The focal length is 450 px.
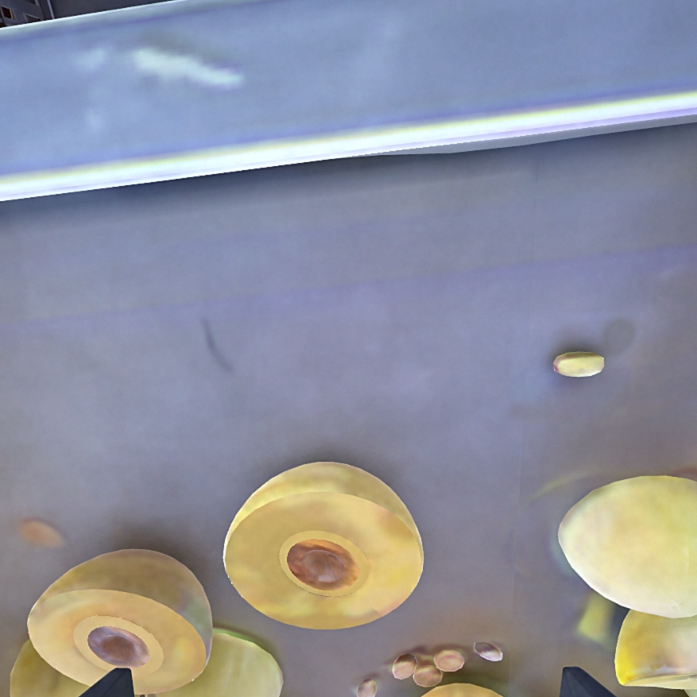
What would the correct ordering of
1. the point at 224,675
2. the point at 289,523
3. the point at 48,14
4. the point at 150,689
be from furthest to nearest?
the point at 48,14
the point at 224,675
the point at 150,689
the point at 289,523

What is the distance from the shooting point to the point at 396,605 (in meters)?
0.15

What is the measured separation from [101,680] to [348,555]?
74mm

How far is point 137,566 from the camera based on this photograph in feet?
0.52

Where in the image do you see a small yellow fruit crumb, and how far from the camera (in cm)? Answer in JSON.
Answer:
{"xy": [586, 366], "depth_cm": 13.9}

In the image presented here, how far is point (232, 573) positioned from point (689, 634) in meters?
0.16

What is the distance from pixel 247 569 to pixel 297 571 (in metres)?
0.02

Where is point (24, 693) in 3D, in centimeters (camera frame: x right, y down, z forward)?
(-14.1, 15.0, 19.6)

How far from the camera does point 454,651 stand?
0.701 feet

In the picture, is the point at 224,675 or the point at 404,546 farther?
the point at 224,675

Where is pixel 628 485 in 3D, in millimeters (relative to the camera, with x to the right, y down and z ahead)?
(97, 48, 156)

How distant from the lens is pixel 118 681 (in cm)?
8.2

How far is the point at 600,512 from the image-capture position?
0.514 ft

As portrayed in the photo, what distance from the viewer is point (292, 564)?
0.14 metres

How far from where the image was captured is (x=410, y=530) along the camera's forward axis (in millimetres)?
135

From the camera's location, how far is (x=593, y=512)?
159 millimetres

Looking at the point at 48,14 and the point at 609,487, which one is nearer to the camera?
the point at 609,487

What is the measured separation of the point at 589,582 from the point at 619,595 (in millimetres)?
11
